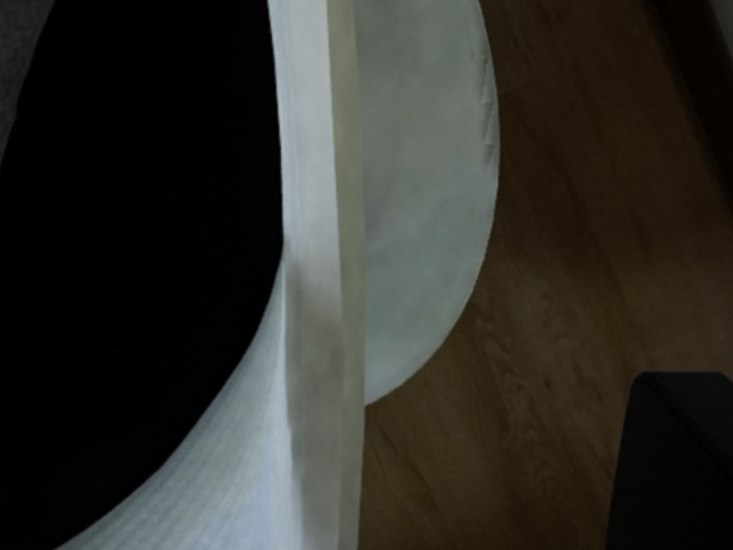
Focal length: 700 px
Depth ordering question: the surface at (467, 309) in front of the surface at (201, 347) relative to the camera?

Nope.

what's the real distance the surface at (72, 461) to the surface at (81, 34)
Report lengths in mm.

140

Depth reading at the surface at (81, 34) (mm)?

207

